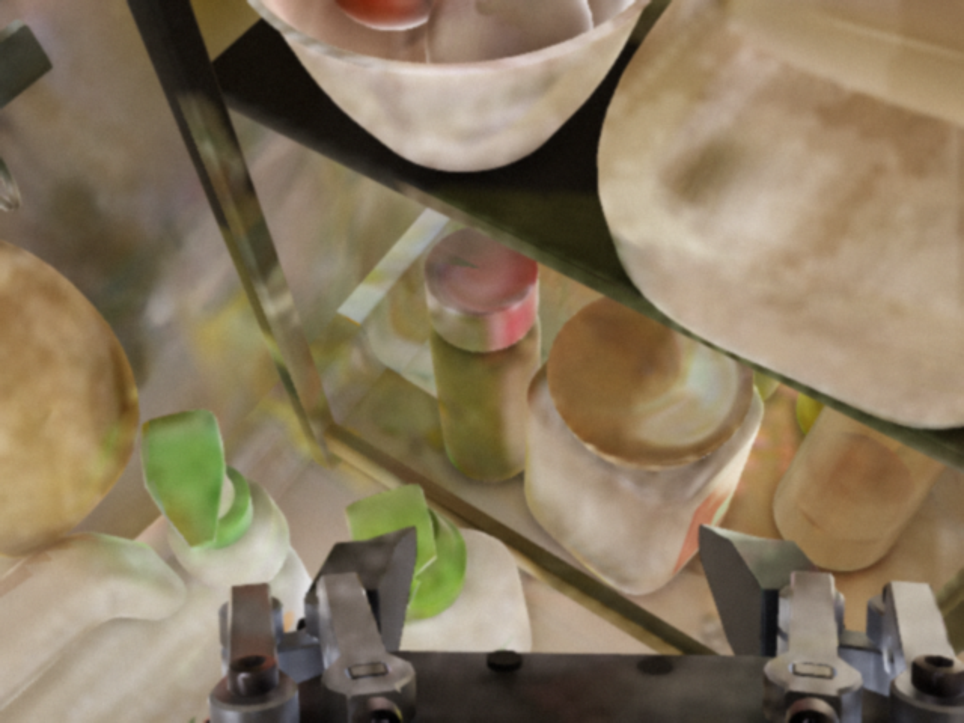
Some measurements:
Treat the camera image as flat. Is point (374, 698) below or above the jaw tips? Point (374, 698) appears below the jaw tips in the camera image.
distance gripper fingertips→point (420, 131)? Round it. Around 14 cm, I'd say.
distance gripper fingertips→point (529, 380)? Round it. Around 30 cm, I'd say.
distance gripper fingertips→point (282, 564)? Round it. Around 22 cm, I'd say.
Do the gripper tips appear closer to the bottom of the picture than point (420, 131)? Yes.
